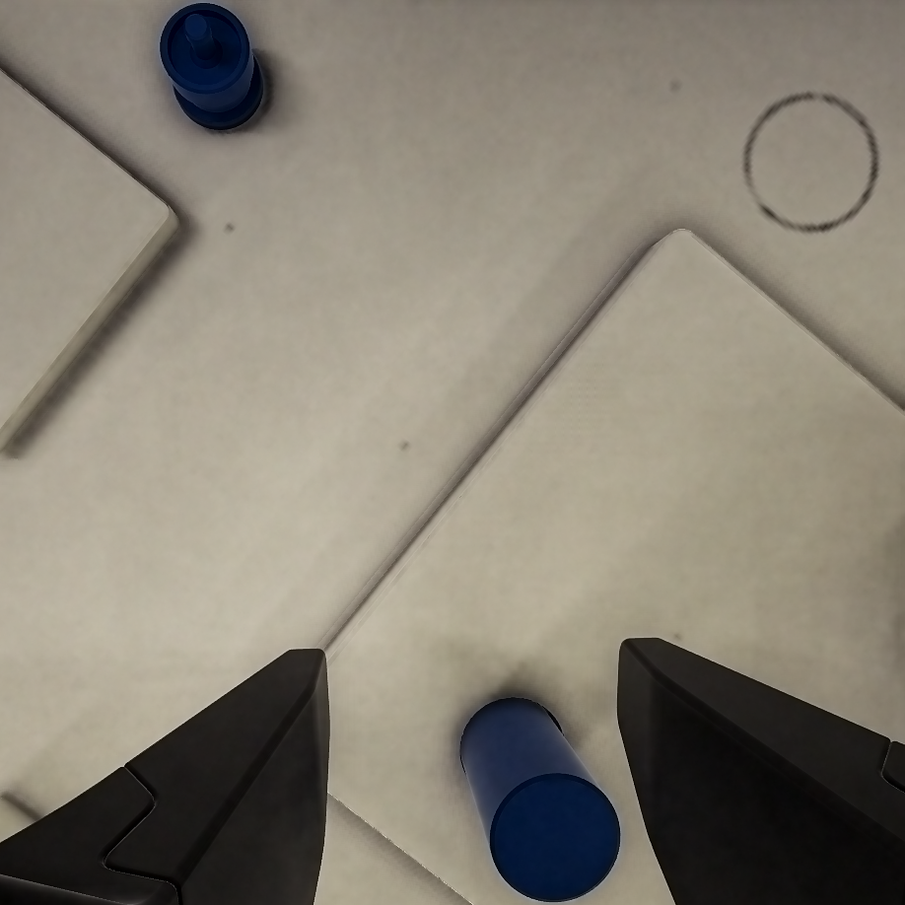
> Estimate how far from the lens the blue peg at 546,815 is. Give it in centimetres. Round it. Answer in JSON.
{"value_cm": 12}
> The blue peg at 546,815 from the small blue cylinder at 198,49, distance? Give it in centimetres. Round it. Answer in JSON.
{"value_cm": 12}
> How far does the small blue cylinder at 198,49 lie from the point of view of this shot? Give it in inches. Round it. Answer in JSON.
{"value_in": 6}
